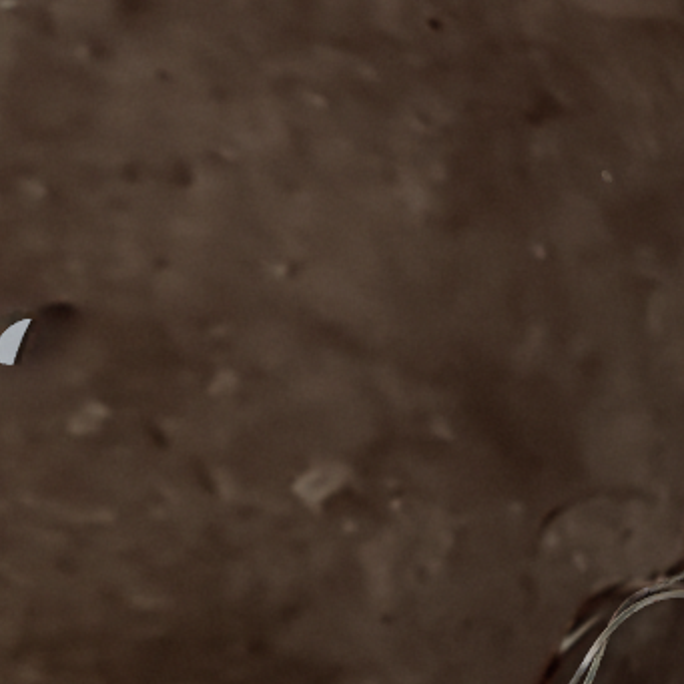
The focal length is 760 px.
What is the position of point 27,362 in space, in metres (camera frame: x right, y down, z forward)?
(-0.158, 0.008, 0.359)

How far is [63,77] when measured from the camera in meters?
0.373

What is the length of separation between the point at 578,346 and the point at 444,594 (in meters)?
0.155

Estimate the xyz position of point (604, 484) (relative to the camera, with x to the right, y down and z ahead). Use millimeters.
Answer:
(152, 76, 413)

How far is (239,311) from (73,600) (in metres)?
0.173

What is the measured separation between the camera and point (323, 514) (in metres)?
0.382

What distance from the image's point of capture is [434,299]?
0.400 metres

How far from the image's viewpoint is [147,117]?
0.379 meters

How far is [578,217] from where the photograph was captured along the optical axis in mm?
420

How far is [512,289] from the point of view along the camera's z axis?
40.9 cm

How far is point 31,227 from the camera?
0.364m

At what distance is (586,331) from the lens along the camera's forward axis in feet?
1.365

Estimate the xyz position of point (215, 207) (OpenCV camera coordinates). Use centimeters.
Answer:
(-6.3, -7.0, 38.3)

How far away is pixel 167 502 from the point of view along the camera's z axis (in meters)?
0.367
